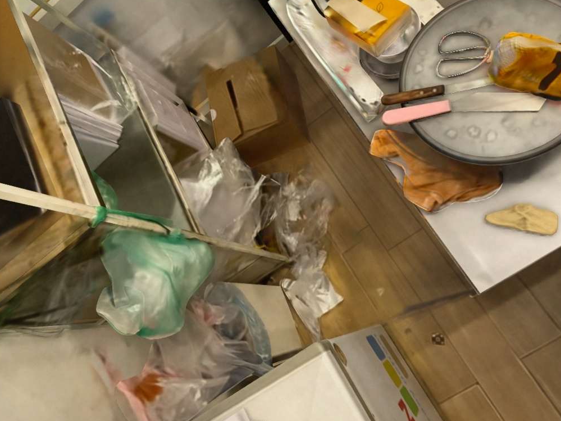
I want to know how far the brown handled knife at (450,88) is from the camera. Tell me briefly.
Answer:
I'd estimate 75.7 centimetres.
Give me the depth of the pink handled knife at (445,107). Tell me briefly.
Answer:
74.6 centimetres from the camera.
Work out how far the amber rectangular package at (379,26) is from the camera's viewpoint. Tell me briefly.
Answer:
The depth is 81.1 centimetres.
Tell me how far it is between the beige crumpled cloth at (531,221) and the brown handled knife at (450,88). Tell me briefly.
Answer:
It's about 27.0 centimetres.
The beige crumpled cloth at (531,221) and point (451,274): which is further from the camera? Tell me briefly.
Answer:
Probably point (451,274).
